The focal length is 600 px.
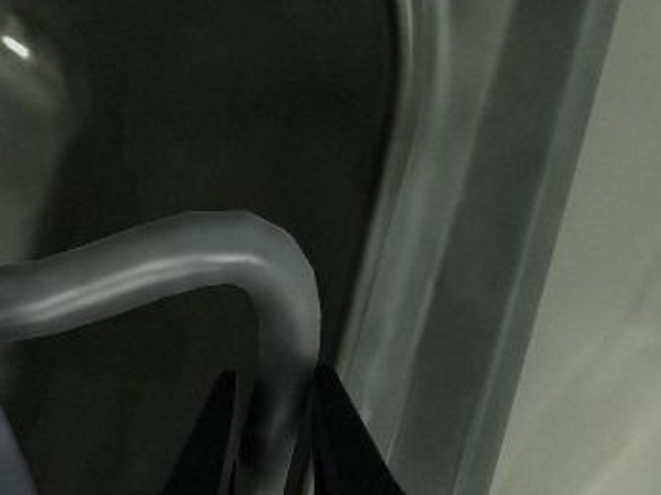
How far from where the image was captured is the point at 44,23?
0.241 metres

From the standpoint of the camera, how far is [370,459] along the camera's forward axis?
0.086m

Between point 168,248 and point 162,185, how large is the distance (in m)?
0.141

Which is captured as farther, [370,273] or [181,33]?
[181,33]

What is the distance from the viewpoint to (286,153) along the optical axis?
0.580 feet

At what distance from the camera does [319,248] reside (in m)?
0.161

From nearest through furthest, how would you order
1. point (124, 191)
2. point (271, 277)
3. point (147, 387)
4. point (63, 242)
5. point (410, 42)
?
point (271, 277)
point (410, 42)
point (147, 387)
point (124, 191)
point (63, 242)

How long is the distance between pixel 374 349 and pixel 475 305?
0.031 meters

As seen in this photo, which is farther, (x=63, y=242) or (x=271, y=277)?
(x=63, y=242)

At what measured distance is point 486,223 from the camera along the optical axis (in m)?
0.169

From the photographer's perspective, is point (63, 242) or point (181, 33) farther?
point (63, 242)

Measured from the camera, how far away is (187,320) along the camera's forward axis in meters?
0.188

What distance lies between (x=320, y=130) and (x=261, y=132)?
2.4 cm

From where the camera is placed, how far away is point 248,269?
8.4 centimetres

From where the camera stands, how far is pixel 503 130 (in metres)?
0.171

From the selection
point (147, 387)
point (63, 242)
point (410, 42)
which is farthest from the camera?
point (63, 242)

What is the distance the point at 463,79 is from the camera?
0.539ft

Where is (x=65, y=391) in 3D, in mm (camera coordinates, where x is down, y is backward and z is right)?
(56, -226, -104)

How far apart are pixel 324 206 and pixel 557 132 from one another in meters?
0.066

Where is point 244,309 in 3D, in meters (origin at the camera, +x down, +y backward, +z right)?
(0.018, -0.173, -0.025)

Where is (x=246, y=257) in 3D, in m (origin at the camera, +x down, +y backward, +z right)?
(0.001, -0.083, -0.012)

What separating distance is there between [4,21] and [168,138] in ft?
0.303

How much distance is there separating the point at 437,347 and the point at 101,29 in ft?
0.567
